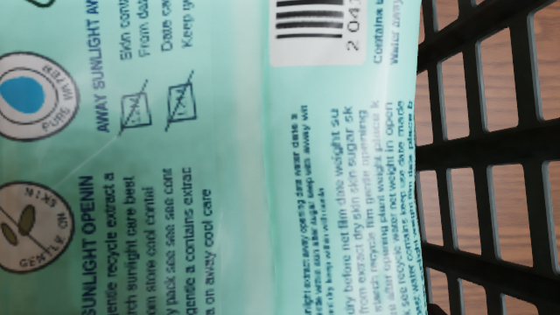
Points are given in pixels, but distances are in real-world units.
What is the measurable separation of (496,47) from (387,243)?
9.78 inches

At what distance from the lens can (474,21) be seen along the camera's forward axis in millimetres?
134

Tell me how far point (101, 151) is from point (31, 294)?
0.071 ft

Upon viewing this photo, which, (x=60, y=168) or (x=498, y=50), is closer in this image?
(x=60, y=168)

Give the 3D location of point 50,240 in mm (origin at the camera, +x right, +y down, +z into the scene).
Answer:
(-32, 12, 66)

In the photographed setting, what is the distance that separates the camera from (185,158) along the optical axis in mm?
72

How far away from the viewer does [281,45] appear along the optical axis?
0.071 metres

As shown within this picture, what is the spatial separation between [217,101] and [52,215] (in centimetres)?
2.8

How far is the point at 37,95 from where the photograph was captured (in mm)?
66

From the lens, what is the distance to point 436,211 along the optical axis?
10.65 inches

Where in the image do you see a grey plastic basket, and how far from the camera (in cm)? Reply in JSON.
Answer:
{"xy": [531, 149], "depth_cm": 11.4}

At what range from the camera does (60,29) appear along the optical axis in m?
0.067

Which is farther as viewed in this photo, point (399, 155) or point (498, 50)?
point (498, 50)

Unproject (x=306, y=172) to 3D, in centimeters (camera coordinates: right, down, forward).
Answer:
(0.4, 0.2, 7.0)

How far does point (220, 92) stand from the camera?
0.236 feet

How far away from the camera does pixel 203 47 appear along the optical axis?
72 millimetres
